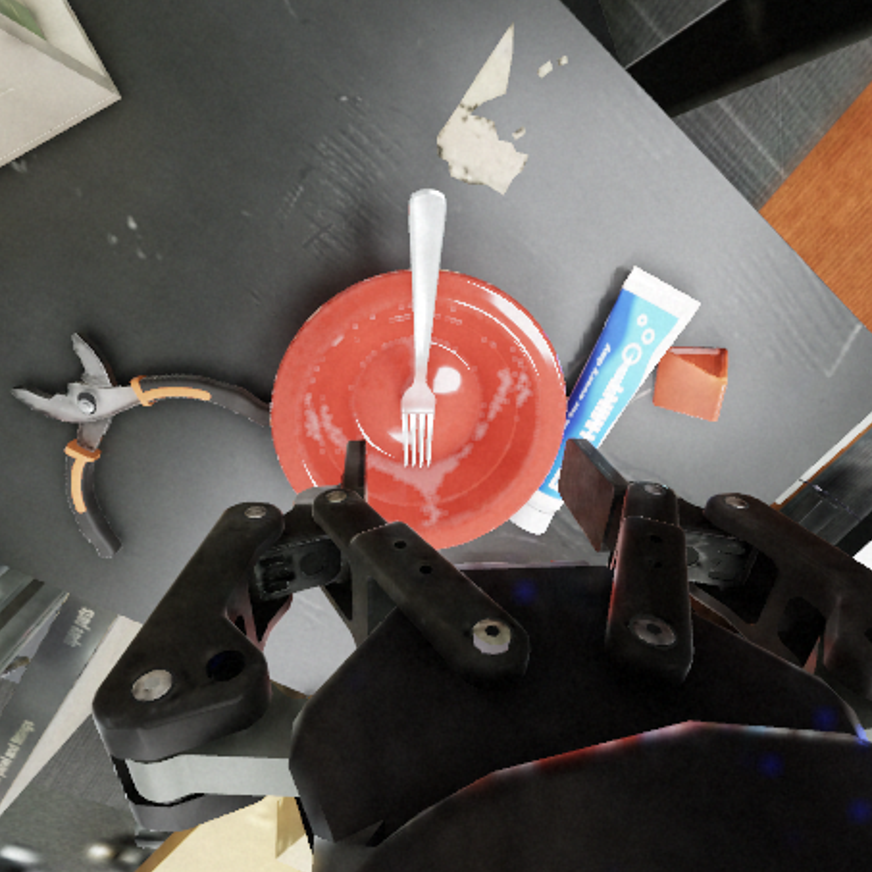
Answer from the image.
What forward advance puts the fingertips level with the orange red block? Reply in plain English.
5.7 inches ahead.
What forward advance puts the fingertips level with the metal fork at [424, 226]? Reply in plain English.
4.5 inches ahead.
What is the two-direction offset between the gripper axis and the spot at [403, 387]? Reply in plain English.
The gripper should go 0.5 inches left and 1.1 inches down.
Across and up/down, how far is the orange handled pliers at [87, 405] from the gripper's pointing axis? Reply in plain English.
Shift 8.5 inches left and 1.2 inches down.
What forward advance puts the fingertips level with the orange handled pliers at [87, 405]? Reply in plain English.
6.1 inches ahead.
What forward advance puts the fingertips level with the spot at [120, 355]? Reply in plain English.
6.7 inches ahead.
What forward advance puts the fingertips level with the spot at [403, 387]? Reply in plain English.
6.6 inches ahead.
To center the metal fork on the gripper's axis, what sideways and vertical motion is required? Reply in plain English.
0.2 inches left and 2.8 inches up.
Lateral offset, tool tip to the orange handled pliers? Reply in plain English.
Should be 8.5 inches left.
